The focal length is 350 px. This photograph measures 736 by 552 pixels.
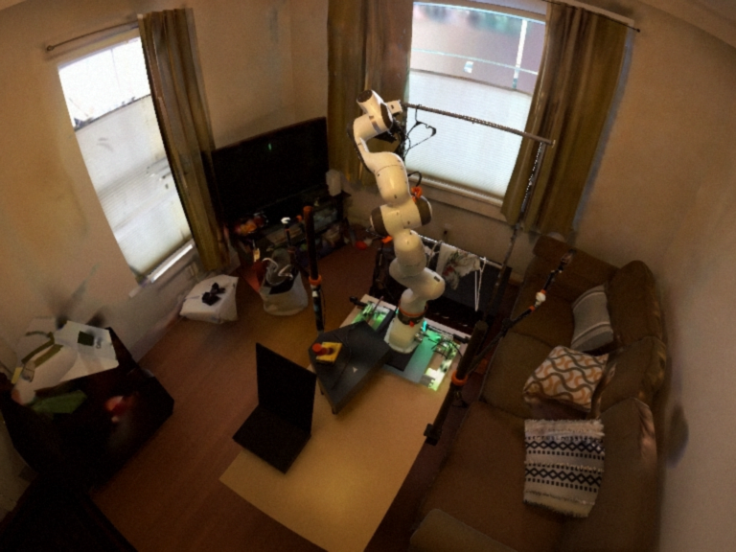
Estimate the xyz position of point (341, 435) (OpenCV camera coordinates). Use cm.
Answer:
(-10.7, 65.0, 133.1)

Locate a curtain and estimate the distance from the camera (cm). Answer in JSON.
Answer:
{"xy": [577, 99], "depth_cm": 175.4}

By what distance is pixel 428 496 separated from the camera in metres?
1.379

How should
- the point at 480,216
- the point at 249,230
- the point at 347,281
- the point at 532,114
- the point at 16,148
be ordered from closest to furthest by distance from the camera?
1. the point at 16,148
2. the point at 532,114
3. the point at 249,230
4. the point at 480,216
5. the point at 347,281

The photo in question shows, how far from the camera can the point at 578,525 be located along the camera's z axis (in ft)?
3.433

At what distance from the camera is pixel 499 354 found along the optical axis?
196.9cm

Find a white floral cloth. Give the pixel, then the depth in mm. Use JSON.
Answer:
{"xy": [461, 265], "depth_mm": 2038}

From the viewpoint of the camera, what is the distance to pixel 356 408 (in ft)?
4.669

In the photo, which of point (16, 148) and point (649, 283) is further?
point (649, 283)

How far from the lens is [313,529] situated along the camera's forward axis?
1.039 metres

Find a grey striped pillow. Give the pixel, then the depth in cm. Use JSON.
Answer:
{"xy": [590, 321], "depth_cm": 189.6}

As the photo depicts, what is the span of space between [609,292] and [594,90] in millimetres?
1374

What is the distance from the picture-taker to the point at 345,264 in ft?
10.455

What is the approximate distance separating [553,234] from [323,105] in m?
2.244

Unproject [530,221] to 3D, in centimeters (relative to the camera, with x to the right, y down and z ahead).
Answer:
(118.7, -39.6, 236.3)

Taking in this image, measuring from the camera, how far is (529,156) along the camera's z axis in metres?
2.078

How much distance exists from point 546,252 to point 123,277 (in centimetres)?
302.2

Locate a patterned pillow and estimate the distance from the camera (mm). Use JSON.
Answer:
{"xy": [568, 372], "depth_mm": 1618}

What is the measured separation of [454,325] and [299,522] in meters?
1.955

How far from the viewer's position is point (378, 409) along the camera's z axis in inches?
55.99

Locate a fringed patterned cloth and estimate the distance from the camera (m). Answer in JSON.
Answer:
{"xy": [580, 453], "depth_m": 1.236}

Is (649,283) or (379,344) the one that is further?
(649,283)

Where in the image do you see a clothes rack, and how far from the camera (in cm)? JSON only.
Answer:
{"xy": [536, 168], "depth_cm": 146.0}
